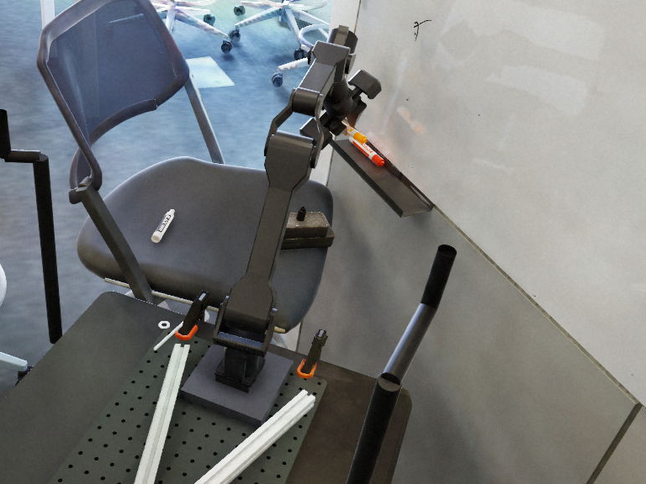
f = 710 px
Operator: What's the z-distance of the whiteboard eraser at pixel x=299, y=244 from the camera? Use feet. Number only.
Robot: 5.0
Operator: dist the marker tray at pixel x=395, y=190 to the surface at x=267, y=313? Use feet. Number only.
Robot: 1.7
Operator: dist the surface at x=235, y=307 to the whiteboard eraser at pixel x=299, y=244? Use feet. Number only.
Robot: 1.5
